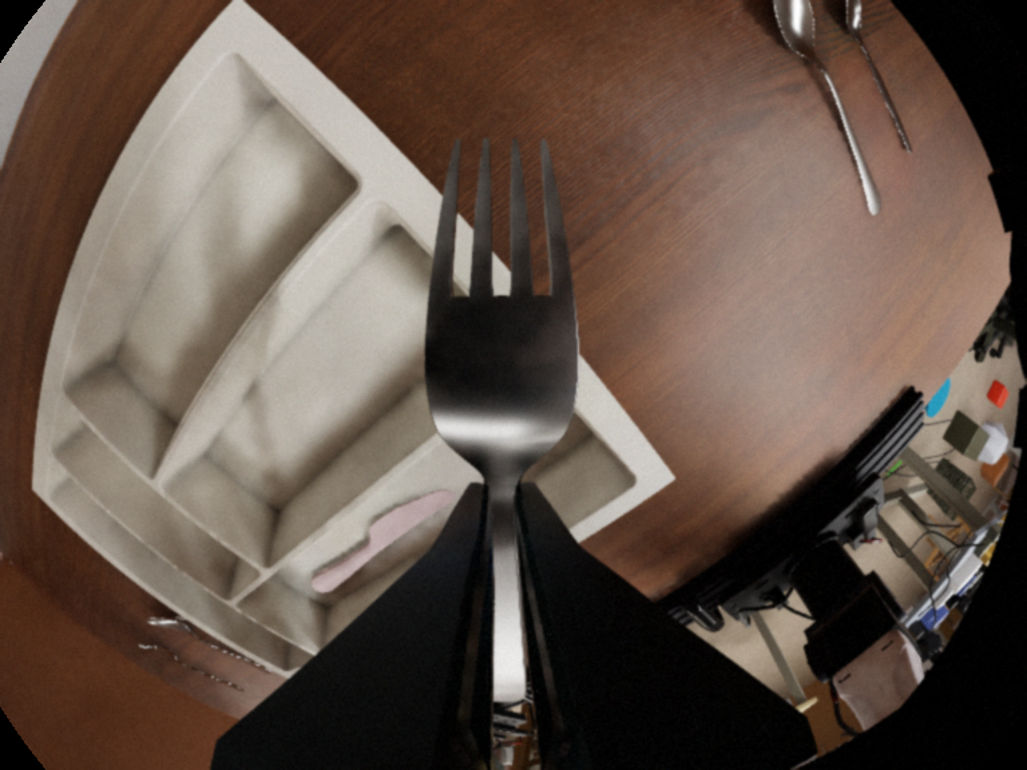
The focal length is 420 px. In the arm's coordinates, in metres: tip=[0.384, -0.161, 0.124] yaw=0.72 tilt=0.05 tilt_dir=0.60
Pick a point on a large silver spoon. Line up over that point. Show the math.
Large silver spoon: at (786, 15)
Going straight down, the gripper lands at: (482, 318)
Error right in the picture: about 0.189 m
Error up in the picture: about 0.204 m
Picture right, in the arm's axes = (cos(yaw), sin(yaw)) = (cos(0.72), sin(0.72)) = (0.752, 0.659)
Picture up, in the arm's axes = (-sin(yaw), cos(yaw)) = (-0.659, 0.752)
Move = error right * picture right + error up * picture up = 0.189 * (0.752, 0.659) + 0.204 * (-0.659, 0.752) = (0.008, 0.278) m
Goal = tip + move = (0.384, -0.161) + (0.008, 0.278) = (0.392, 0.117) m
Length of the move = sqrt(0.008^2 + 0.278^2) = 0.278 m
Lined up already (within 0.02 m)? 0.278 >= 0.02, so no
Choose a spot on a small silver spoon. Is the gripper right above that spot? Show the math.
Small silver spoon: at (885, 99)
Going straight down, the gripper lands at: (482, 318)
Error right in the picture: about 0.299 m
Error up in the picture: about 0.177 m
Picture right, in the arm's axes = (cos(yaw), sin(yaw)) = (cos(0.72), sin(0.72)) = (0.752, 0.659)
Picture up, in the arm's axes = (-sin(yaw), cos(yaw)) = (-0.659, 0.752)
Move = error right * picture right + error up * picture up = 0.299 * (0.752, 0.659) + 0.177 * (-0.659, 0.752) = (0.108, 0.330) m
Goal = tip + move = (0.384, -0.161) + (0.108, 0.330) = (0.492, 0.169) m
Length of the move = sqrt(0.108^2 + 0.330^2) = 0.347 m
Lined up (within 0.02 m)? 0.347 >= 0.02, so no
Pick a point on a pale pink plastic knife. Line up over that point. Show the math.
Pale pink plastic knife: at (432, 503)
Going straight down, the gripper lands at: (482, 318)
Error right in the picture: about -0.042 m
Error up in the picture: about -0.128 m
Picture right, in the arm's axes = (cos(yaw), sin(yaw)) = (cos(0.72), sin(0.72)) = (0.752, 0.659)
Picture up, in the arm's axes = (-sin(yaw), cos(yaw)) = (-0.659, 0.752)
Move = error right * picture right + error up * picture up = -0.042 * (0.752, 0.659) + (-0.128) * (-0.659, 0.752) = (0.053, -0.124) m
Goal = tip + move = (0.384, -0.161) + (0.053, -0.124) = (0.437, -0.285) m
Length of the move = sqrt(0.053^2 + (-0.124)^2) = 0.135 m
Lined up already (within 0.02 m)? 0.135 >= 0.02, so no
